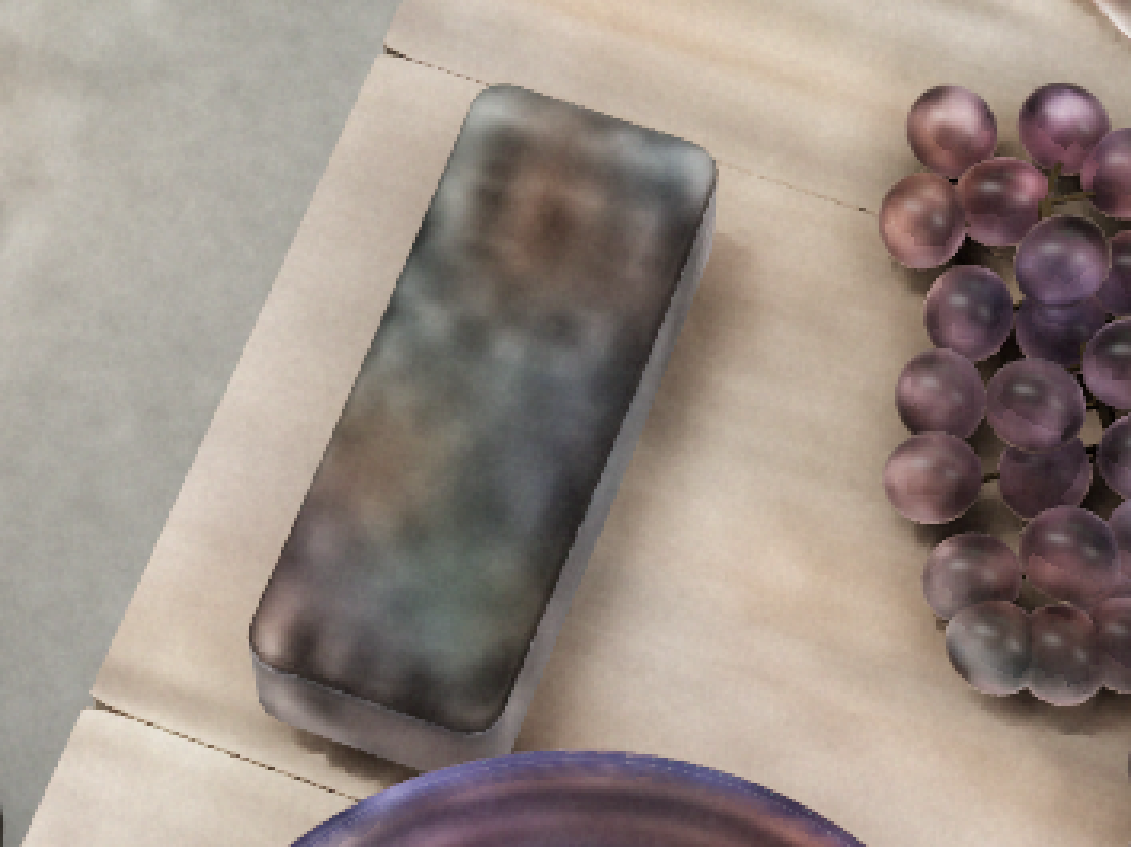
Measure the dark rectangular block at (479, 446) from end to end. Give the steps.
True span ≈ 13.5 cm
Opposite edges: (355, 747), (615, 118)
Apparent span = √((615 - 355)² + (747 - 118)²) = 681 px
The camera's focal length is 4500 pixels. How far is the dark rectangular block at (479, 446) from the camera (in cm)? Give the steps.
Depth = focal length × true span / apparent span = 4500 × 13.5 / 681 = 89.2 cm
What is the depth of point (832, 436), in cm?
88.9
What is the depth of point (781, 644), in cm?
87.2
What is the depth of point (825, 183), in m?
0.912
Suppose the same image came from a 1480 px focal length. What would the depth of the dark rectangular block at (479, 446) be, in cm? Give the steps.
Depth = focal length × true span / apparent span = 1480 × 13.5 / 681 = 29.3 cm
